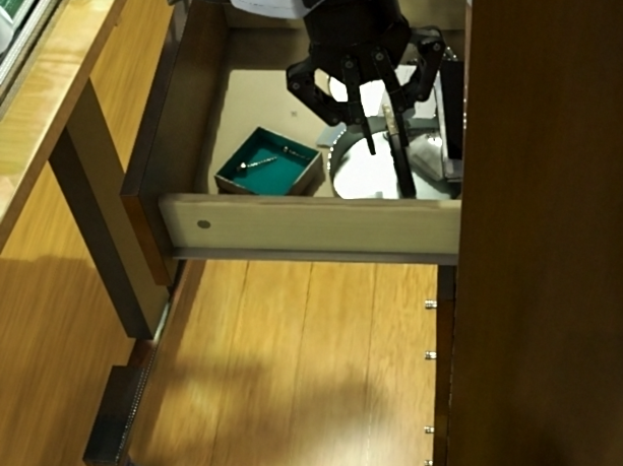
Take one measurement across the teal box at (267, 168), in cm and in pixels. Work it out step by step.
True span ≈ 7.5 cm
Edges: (232, 154), (306, 185)
Apparent span = √((306 - 232)² + (185 - 154)²) = 80 px
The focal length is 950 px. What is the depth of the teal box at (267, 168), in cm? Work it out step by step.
Distance = focal length × true span / apparent span = 950 × 7.5 / 80 = 89.1 cm
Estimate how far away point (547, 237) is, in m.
0.714
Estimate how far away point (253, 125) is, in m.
0.912
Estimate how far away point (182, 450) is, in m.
1.781
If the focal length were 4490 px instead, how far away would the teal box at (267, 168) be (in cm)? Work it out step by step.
Distance = focal length × true span / apparent span = 4490 × 7.5 / 80 = 420.9 cm
